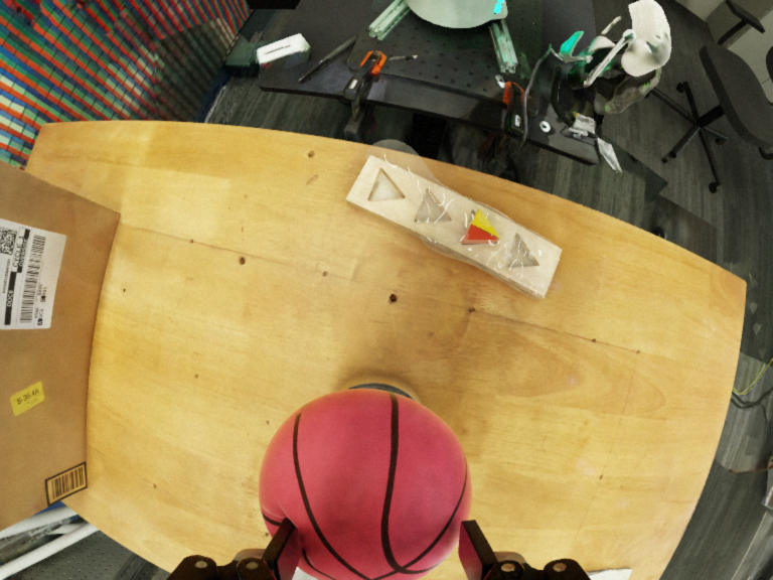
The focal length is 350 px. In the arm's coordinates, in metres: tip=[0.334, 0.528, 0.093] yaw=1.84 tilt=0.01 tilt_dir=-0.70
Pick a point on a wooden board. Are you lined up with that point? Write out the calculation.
Wooden board: pixel (466, 226)
Where the gripper would land: (381, 514)
Offset right in the image ≈ 0.075 m
Offset up in the image ≈ 0.186 m
Image right, in the arm's axes = (cos(yaw), sin(yaw)) = (cos(1.84), sin(1.84)) = (-0.266, 0.964)
Image up, in the arm's axes = (-sin(yaw), cos(yaw)) = (-0.964, -0.266)
Move = offset right * image right + offset up * image up = 0.075 * (-0.266, 0.964) + 0.186 * (-0.964, -0.266) = (-0.199, 0.023) m
Goal = tip + move = (0.334, 0.528) + (-0.199, 0.023) = (0.135, 0.551) m
Length of the move = sqrt((-0.199)^2 + 0.023^2) = 0.200 m
Lined up (within 0.02 m)? 0.200 >= 0.02, so no
